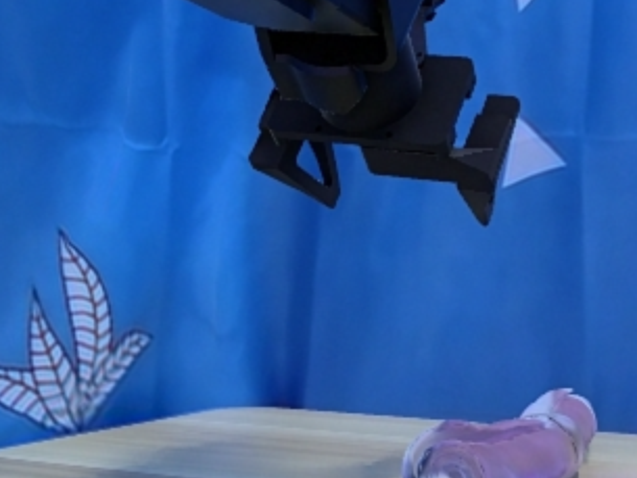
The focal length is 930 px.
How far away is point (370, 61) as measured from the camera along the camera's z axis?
0.442 metres

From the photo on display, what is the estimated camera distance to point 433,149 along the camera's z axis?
46.9cm

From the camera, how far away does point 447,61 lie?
0.501 metres

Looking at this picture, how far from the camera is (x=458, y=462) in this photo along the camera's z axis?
14.64 inches

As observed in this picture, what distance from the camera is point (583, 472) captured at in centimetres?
49.7

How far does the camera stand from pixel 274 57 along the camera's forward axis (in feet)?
1.522

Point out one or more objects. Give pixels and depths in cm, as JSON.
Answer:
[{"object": "pink rolled towel", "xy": [562, 426], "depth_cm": 46.9}]
